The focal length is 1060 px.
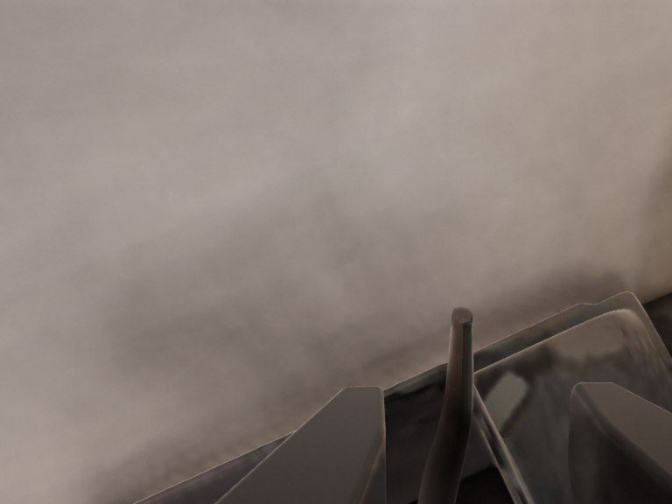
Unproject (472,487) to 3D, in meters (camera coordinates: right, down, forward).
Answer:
(0.027, 0.047, 0.210)

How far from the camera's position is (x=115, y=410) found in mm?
216

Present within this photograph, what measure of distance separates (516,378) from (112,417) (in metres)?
0.08

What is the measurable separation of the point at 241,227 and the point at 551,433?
0.08 meters

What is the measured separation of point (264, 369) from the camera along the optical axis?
22.4 centimetres

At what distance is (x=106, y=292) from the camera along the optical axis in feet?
0.57

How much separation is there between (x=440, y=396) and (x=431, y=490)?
0.02m

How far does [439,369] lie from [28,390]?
0.09m

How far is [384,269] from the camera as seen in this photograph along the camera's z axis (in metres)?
0.20

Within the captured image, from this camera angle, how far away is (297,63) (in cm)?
14.1

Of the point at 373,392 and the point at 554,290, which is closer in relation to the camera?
the point at 373,392

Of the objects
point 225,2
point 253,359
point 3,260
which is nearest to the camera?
point 225,2

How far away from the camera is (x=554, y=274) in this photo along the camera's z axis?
0.23 metres

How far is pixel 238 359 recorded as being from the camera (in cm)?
21.5

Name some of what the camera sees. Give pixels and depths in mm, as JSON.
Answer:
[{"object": "thin dark rod", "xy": [442, 471], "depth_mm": 153}]

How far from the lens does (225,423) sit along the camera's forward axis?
0.24 meters

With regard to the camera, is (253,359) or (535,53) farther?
(253,359)

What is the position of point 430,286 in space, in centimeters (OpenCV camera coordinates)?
(1.9, 0.7, 21.6)
